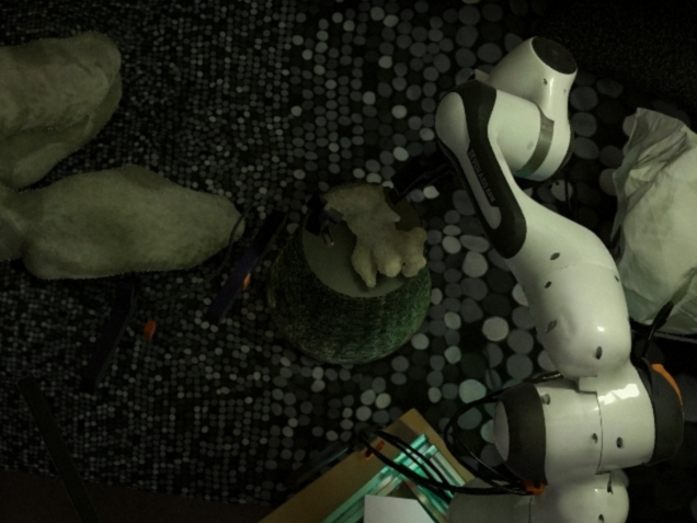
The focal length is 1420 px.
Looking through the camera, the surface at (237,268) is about 1.94 m away.
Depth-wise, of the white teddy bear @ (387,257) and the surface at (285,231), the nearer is the white teddy bear @ (387,257).
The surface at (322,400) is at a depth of 2.40 m.
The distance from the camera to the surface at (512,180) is 1.68 m.
